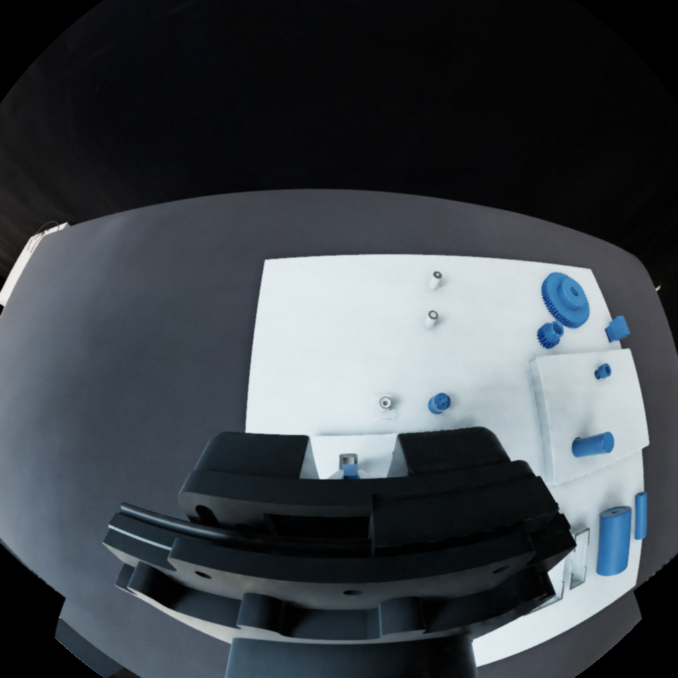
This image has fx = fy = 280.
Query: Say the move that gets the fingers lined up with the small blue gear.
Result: Right 0.177 metres and up 0.056 metres
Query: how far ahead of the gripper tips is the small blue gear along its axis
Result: 0.077 metres
